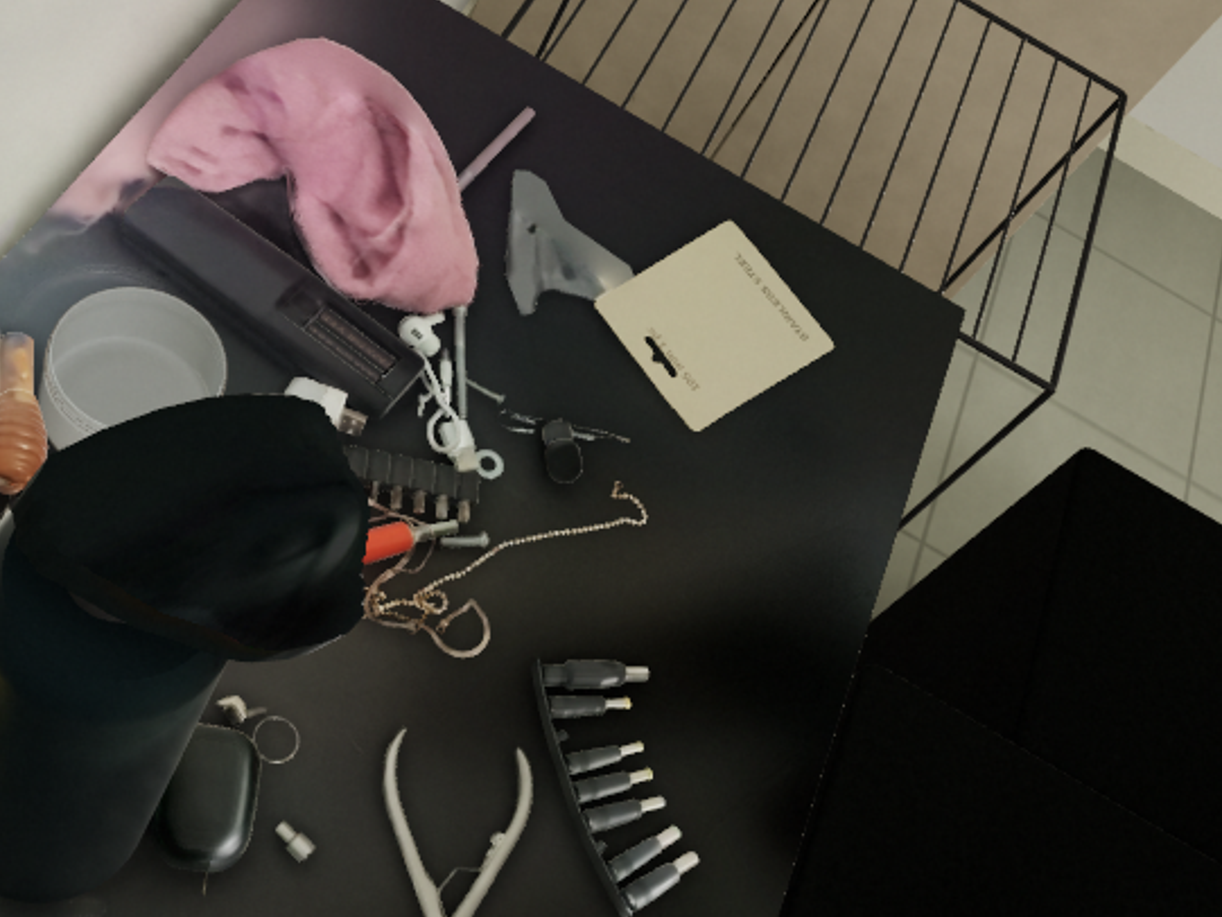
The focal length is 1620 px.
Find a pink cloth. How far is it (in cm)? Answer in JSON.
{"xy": [400, 188], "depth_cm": 83.5}
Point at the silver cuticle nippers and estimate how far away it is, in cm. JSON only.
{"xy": [500, 850], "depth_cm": 69.6}
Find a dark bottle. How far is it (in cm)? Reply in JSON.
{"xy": [91, 780], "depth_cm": 51.6}
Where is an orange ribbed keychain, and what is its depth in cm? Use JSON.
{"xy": [14, 450], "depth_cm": 70.3}
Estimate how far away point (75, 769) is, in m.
0.507
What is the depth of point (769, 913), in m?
0.728
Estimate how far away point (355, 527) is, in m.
0.471
